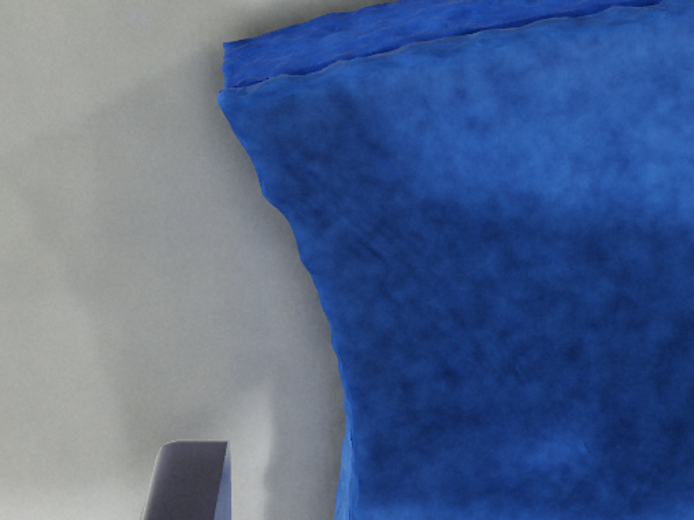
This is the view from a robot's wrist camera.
So how far is the blue sponge seen at (498,219) from the spot at pixel (73,96)? Use meters. About 0.056 metres.
Give the depth of the spot at pixel (522,472) relative to the camera. Use meters. It's roughly 0.170 metres from the lens.
Range to the blue sponge seen at (498,219)? Use meters. I'd say 0.160 metres.
How much farther off is the spot at pixel (164,422) than the spot at pixel (676,29)? Use meters. Something like 0.042 metres.
Compute the depth of the spot at pixel (73,96) in camera coordinates. Use meters. The spot at pixel (73,96) sits about 0.181 metres away.
